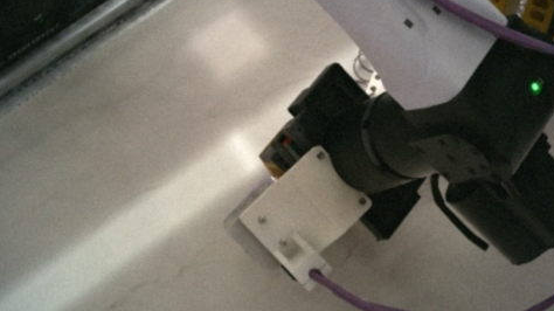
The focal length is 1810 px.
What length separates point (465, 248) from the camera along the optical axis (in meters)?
1.22

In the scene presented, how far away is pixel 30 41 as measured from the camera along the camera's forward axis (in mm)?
1308

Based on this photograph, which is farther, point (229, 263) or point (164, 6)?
point (164, 6)

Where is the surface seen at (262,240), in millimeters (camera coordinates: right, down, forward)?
(-9, 52, 1113)

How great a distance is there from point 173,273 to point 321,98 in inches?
6.69

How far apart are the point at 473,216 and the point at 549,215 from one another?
0.155 feet

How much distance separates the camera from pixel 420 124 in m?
1.01

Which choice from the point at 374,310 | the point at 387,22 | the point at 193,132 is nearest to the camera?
the point at 387,22

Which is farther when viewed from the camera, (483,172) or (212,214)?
(212,214)

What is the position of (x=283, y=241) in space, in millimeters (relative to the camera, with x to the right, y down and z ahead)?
(4, 53, 1113)

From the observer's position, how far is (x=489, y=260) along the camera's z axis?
3.972 ft

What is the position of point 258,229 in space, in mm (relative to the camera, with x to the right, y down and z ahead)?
(-11, 46, 1112)

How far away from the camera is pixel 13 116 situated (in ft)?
4.24

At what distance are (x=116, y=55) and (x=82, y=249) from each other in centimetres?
15.7

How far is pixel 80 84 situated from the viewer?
130.0cm

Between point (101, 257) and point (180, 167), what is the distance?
0.09 meters

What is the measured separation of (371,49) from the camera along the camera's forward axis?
0.99 m

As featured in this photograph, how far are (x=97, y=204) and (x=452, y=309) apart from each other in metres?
0.26

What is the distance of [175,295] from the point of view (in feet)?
3.98

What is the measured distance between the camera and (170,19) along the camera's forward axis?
132.2 centimetres

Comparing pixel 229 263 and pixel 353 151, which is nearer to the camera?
pixel 353 151

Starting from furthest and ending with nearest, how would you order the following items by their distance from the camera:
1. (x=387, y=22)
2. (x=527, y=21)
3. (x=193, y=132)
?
(x=193, y=132) > (x=527, y=21) > (x=387, y=22)
